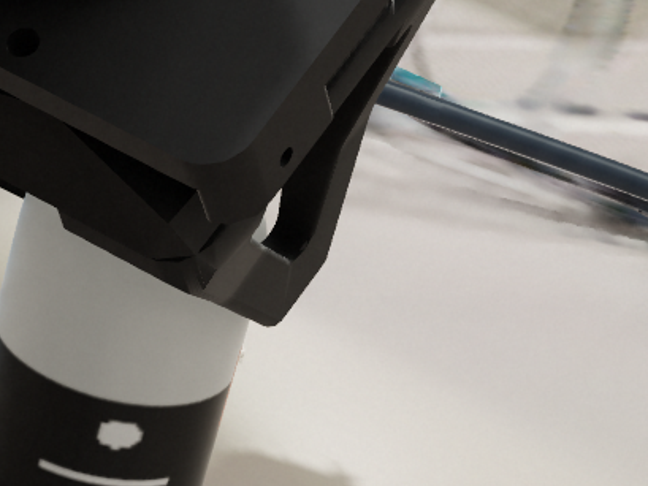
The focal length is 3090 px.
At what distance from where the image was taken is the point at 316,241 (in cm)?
43.8

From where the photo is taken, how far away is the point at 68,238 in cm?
42.8

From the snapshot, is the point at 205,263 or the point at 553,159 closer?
the point at 205,263

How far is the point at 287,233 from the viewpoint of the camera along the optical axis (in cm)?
43.6

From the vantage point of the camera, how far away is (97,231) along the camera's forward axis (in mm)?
371

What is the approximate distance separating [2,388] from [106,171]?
0.088 metres

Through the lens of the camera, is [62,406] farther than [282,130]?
Yes

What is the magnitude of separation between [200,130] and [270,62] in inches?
0.45

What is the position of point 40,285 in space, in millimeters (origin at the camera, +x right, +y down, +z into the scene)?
(-40, 6, 433)

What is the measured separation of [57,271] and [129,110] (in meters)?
0.088

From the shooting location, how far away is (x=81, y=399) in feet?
1.427

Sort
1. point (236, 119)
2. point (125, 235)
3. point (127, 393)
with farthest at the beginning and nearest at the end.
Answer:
1. point (127, 393)
2. point (125, 235)
3. point (236, 119)

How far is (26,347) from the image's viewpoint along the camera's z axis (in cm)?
43.7

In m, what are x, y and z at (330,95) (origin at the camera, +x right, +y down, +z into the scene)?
(0.001, -0.018, 0.377)

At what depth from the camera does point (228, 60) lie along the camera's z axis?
34.7 centimetres

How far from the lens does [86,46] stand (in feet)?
1.150
